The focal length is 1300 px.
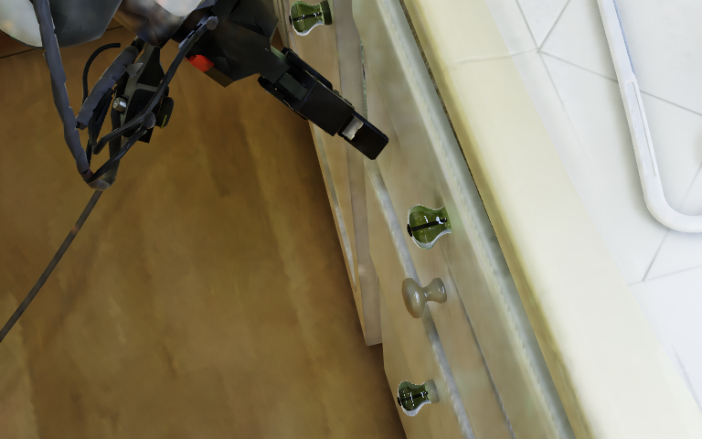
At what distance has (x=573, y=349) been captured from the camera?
0.631 meters

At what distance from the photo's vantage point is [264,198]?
1.754 m

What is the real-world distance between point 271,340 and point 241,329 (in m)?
0.041

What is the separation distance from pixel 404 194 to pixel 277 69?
16.3 centimetres

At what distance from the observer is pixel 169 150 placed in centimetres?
180.3

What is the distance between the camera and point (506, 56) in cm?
73.1

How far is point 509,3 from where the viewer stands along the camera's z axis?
0.750 m

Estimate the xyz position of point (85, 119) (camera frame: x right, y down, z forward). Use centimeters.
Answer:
(-18.2, -6.9, 89.4)

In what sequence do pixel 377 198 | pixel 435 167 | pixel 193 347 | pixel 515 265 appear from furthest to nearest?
pixel 193 347, pixel 377 198, pixel 435 167, pixel 515 265

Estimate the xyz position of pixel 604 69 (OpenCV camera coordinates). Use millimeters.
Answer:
(141, -83, 723)

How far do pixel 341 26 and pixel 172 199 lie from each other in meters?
0.724

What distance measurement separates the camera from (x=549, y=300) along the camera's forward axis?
64.5 cm

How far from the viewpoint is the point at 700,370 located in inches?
24.71

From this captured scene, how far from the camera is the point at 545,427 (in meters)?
0.736

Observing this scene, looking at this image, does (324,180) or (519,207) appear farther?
(324,180)

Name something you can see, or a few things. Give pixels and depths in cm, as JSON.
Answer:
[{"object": "power cord", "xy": [69, 239], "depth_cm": 145.0}, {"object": "white plastic hanger", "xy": [631, 84], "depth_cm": 70.9}]

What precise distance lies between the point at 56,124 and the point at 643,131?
1282 millimetres

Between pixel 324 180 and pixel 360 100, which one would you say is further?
pixel 324 180
